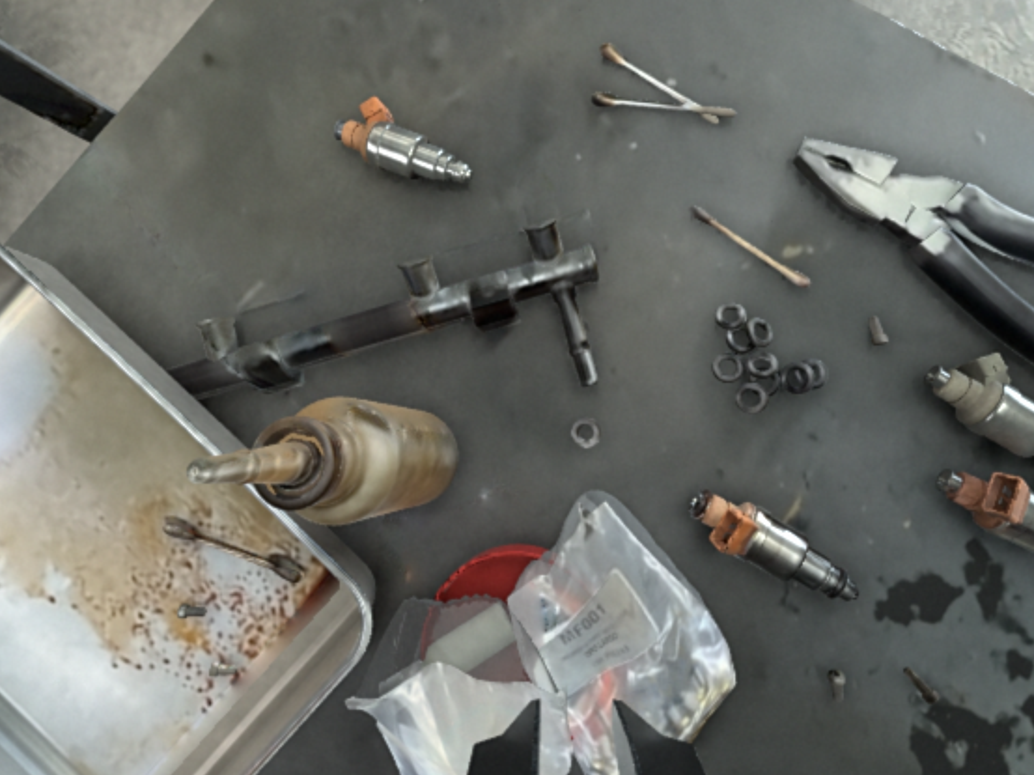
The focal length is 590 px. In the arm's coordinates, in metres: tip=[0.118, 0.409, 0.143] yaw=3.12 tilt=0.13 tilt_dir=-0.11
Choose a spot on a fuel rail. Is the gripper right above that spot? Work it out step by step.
Fuel rail: at (435, 305)
Spot straight below the gripper: (594, 591)
Gap right in the image ≈ -0.077 m
Gap up in the image ≈ 0.128 m
Image right, in the arm's axes = (cos(yaw), sin(yaw)) = (cos(3.12), sin(3.12)) = (-1.000, 0.022)
Image up, in the arm's axes = (-sin(yaw), cos(yaw)) = (-0.022, -1.000)
Move = gap right · image right + gap up · image up = -0.077 · (-1.000, 0.022) + 0.128 · (-0.022, -1.000) = (0.074, -0.130) m
Goal = tip + move = (0.118, 0.409) + (0.074, -0.130) = (0.192, 0.279) m
Length of the move = √(0.074² + (-0.130)²) = 0.150 m
Lined up (within 0.02 m)? 0.150 ≥ 0.02, so no
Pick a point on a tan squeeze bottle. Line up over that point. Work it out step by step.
Tan squeeze bottle: at (404, 439)
Spot straight below the gripper: (594, 591)
Gap right in the image ≈ -0.071 m
Gap up in the image ≈ 0.066 m
Image right, in the arm's axes = (cos(yaw), sin(yaw)) = (cos(3.12), sin(3.12)) = (-1.000, 0.022)
Image up, in the arm's axes = (-sin(yaw), cos(yaw)) = (-0.022, -1.000)
Move = gap right · image right + gap up · image up = -0.071 · (-1.000, 0.022) + 0.066 · (-0.022, -1.000) = (0.070, -0.068) m
Goal = tip + move = (0.118, 0.409) + (0.070, -0.068) = (0.188, 0.341) m
Length of the move = √(0.070² + (-0.068)²) = 0.098 m
Lined up before moving (within 0.02 m)? 0.098 ≥ 0.02, so no
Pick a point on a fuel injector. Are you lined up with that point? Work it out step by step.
Fuel injector: at (992, 501)
Spot straight below the gripper: (594, 591)
Gap right in the image ≈ 0.163 m
Gap up in the image ≈ 0.041 m
Image right, in the arm's axes = (cos(yaw), sin(yaw)) = (cos(3.12), sin(3.12)) = (-1.000, 0.022)
Image up, in the arm's axes = (-sin(yaw), cos(yaw)) = (-0.022, -1.000)
Move = gap right · image right + gap up · image up = 0.163 · (-1.000, 0.022) + 0.041 · (-0.022, -1.000) = (-0.164, -0.037) m
Goal = tip + move = (0.118, 0.409) + (-0.164, -0.037) = (-0.046, 0.372) m
Length of the move = √((-0.164)² + (-0.037)²) = 0.168 m
Lined up (within 0.02 m)? 0.168 ≥ 0.02, so no
